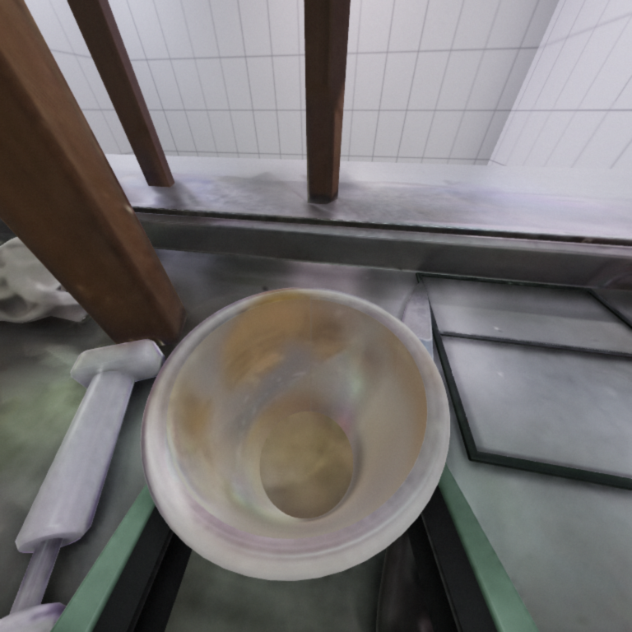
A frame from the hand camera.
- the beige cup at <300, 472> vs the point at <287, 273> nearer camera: The beige cup at <300, 472>.
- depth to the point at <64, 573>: 104 millimeters.
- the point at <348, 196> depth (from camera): 400 millimeters.
